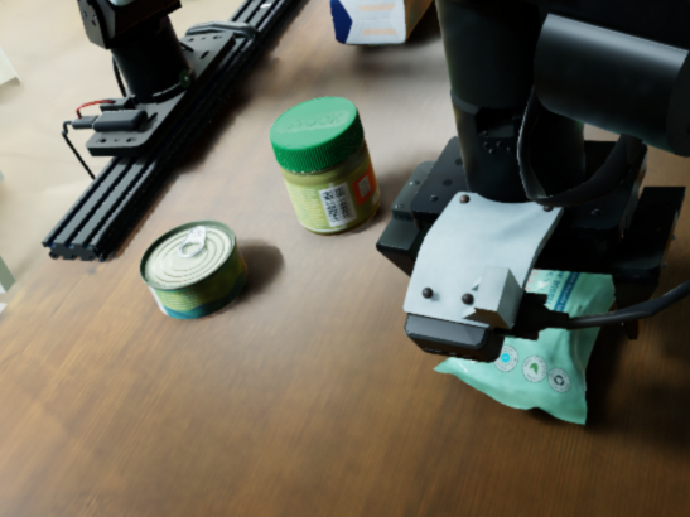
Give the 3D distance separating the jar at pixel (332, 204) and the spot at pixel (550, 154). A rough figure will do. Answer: 24 cm
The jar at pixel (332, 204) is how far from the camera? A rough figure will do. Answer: 59 cm
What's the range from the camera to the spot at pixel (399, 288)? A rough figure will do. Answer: 55 cm
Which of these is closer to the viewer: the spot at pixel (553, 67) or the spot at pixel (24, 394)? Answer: The spot at pixel (553, 67)
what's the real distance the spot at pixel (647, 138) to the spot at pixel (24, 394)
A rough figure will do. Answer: 46 cm
